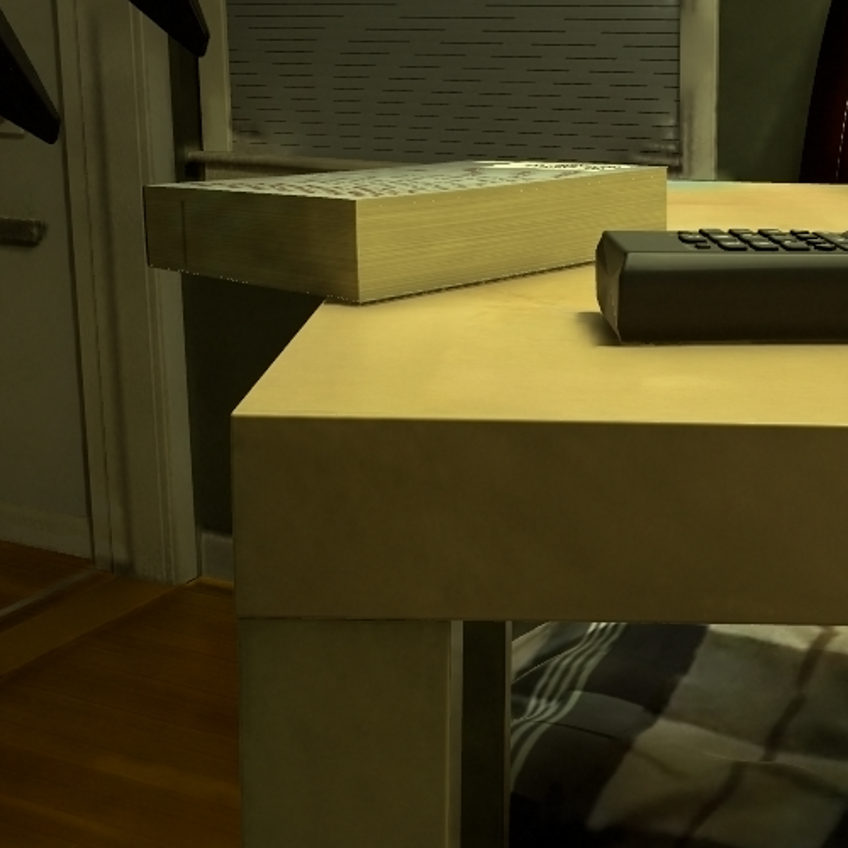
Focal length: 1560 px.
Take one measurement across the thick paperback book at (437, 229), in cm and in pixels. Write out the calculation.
Real size ≈ 19.7 cm
Edge pixels: (146, 252), (666, 212)
Size in the image = √((666 − 146)² + (252 − 212)²) = 522 px
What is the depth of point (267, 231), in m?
0.509
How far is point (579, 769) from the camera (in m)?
1.018
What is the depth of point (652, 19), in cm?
250.9
